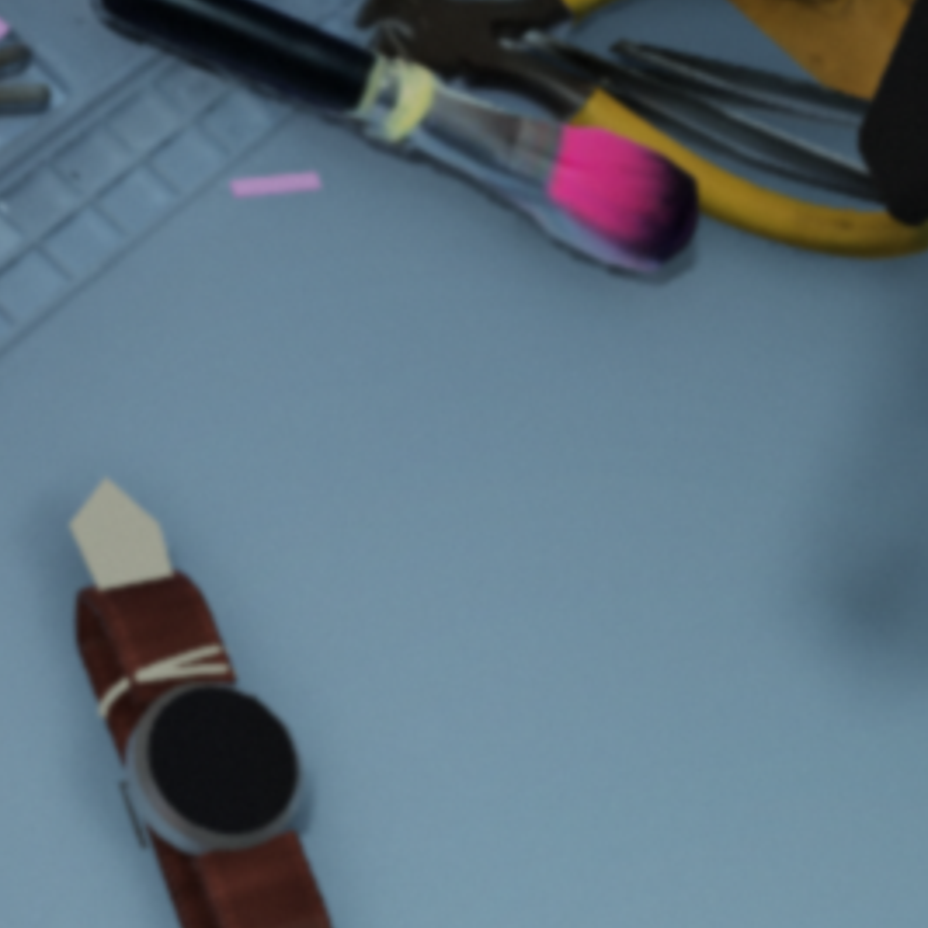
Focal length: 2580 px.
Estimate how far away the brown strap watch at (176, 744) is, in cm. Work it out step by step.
Physical span ≈ 2.6 cm
Edge pixels: (122, 763), (273, 712)
Apparent span = √((273 − 122)² + (763 − 712)²) = 159 px
Distance from the camera = focal length × physical span / apparent span = 2580 × 2.6 / 159 = 42.2 cm
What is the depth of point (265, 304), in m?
0.47
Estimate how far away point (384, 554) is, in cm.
44.8
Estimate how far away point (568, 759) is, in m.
0.44
